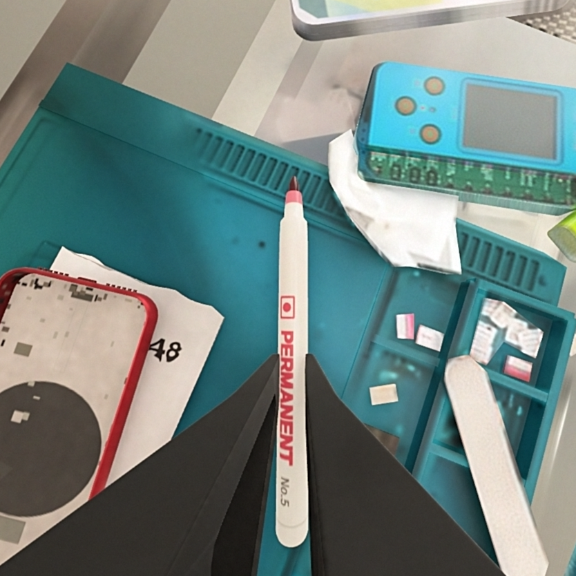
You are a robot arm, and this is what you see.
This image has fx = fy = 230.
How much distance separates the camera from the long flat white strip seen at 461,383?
~96 millimeters
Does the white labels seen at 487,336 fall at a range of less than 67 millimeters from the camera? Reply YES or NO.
NO
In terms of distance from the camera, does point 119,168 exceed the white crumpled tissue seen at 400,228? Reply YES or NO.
YES
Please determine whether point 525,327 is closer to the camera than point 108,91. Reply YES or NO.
YES
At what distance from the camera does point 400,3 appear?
~119 millimeters
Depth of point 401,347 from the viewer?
~107 millimeters
